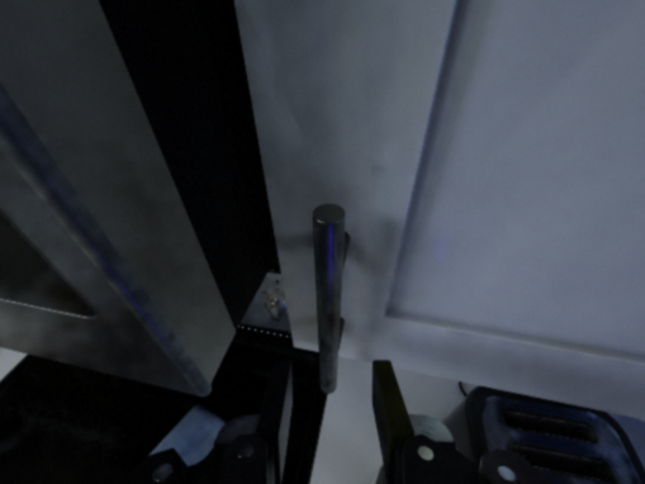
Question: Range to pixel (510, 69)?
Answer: 0.090 metres.

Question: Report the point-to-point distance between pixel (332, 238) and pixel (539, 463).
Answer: 0.624 metres.

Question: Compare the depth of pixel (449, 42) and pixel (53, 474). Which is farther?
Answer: Pixel (53, 474).

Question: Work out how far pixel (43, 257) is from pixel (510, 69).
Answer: 0.148 metres.

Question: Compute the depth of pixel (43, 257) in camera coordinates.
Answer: 0.080 metres.

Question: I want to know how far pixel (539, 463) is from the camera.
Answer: 0.470 metres.

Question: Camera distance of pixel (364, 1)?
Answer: 0.082 metres.

